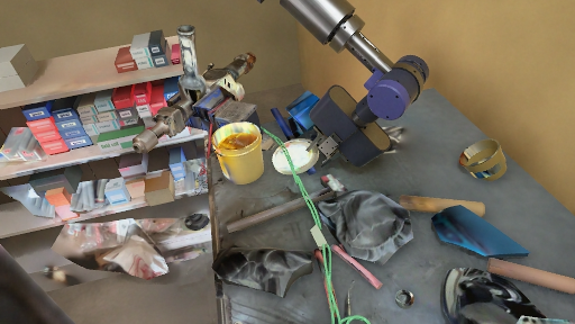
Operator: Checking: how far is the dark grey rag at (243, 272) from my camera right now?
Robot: 65 cm
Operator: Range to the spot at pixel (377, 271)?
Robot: 64 cm
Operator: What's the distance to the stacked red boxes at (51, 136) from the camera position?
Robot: 149 cm
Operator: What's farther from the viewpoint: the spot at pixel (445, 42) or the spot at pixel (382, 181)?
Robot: the spot at pixel (445, 42)
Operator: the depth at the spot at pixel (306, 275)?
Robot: 65 cm
